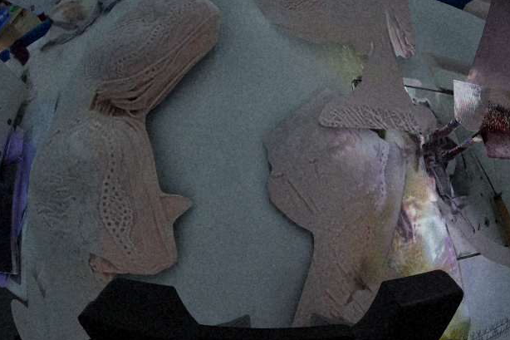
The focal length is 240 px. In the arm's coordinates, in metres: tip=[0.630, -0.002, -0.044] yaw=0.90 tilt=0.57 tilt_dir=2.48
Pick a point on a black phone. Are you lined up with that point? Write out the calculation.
Black phone: pixel (11, 182)
Spot straight below the gripper: (280, 312)
Error right in the image ~ -0.369 m
Error up in the image ~ 0.100 m
Image right, in the arm's axes = (cos(yaw), sin(yaw)) = (cos(0.90), sin(0.90)) = (0.622, 0.783)
Image up, in the arm's axes = (-sin(yaw), cos(yaw)) = (-0.783, 0.622)
Move = error right * image right + error up * image up = -0.369 * (0.622, 0.783) + 0.100 * (-0.783, 0.622) = (-0.308, -0.227) m
Goal = tip + move = (0.630, -0.002) + (-0.308, -0.227) = (0.322, -0.229) m
Distance to move = sqrt((-0.308)**2 + (-0.227)**2) = 0.383 m
Lined up (within 0.02 m)? 0.383 >= 0.02, so no
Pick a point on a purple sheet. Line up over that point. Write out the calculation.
Purple sheet: pixel (21, 238)
Spot straight below the gripper: (280, 312)
Error right in the image ~ -0.333 m
Error up in the image ~ 0.028 m
Image right, in the arm's axes = (cos(yaw), sin(yaw)) = (cos(0.90), sin(0.90)) = (0.622, 0.783)
Image up, in the arm's axes = (-sin(yaw), cos(yaw)) = (-0.783, 0.622)
Move = error right * image right + error up * image up = -0.333 * (0.622, 0.783) + 0.028 * (-0.783, 0.622) = (-0.229, -0.243) m
Goal = tip + move = (0.630, -0.002) + (-0.229, -0.243) = (0.401, -0.245) m
Distance to move = sqrt((-0.229)**2 + (-0.243)**2) = 0.334 m
Lined up before the move (within 0.02 m)? 0.334 >= 0.02, so no
